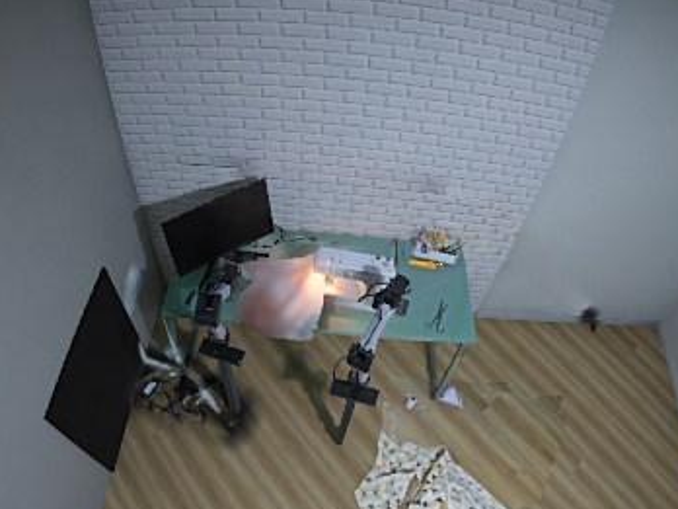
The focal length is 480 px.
The estimated depth of the black monitor near column 240, row 223 from the camera is 227 centimetres.
In camera coordinates, the pale pink fabric near column 269, row 311 has a depth of 223 centimetres.
Going straight from the dark board near column 104, row 350 to the point at column 404, row 445 covers 173 centimetres.
Taking depth into account, the black monitor near column 240, row 223 and the pale pink fabric near column 269, row 311 are 45 centimetres apart.
In this photo, of the point at column 129, row 361 and the dark board near column 104, row 350, the one closer to the camera is the dark board near column 104, row 350.
